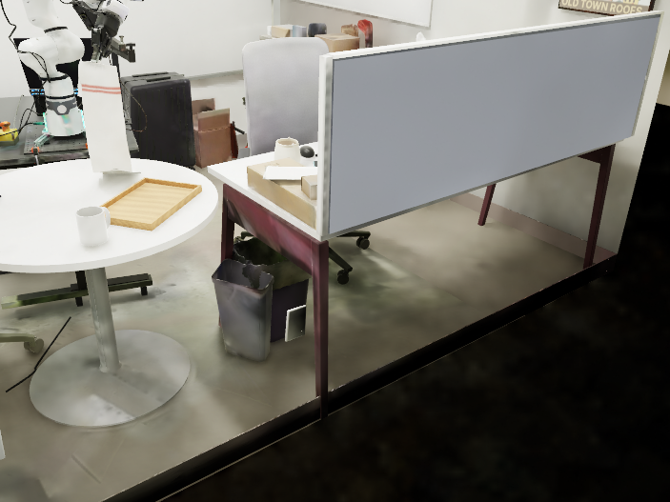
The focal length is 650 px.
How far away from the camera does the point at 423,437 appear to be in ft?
7.54

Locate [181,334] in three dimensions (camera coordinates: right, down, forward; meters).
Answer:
(-0.667, 0.365, 2.819)

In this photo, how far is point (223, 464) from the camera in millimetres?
2143

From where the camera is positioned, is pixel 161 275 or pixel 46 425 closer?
pixel 46 425

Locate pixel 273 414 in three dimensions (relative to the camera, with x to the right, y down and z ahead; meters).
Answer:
(-0.228, 0.603, 2.383)

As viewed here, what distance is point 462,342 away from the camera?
278.1 cm

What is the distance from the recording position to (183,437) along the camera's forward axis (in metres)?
2.27

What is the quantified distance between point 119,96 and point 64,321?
46.45 inches

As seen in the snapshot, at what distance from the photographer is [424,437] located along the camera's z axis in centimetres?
229.9

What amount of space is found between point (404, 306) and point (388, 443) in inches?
36.02

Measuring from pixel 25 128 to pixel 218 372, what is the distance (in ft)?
4.69

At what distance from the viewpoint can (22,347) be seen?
8.890ft

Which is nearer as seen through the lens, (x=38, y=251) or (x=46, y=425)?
(x=38, y=251)

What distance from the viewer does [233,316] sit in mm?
2580

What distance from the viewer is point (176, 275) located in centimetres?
327.5

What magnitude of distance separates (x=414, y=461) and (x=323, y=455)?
12.11 inches

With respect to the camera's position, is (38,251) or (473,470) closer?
(38,251)
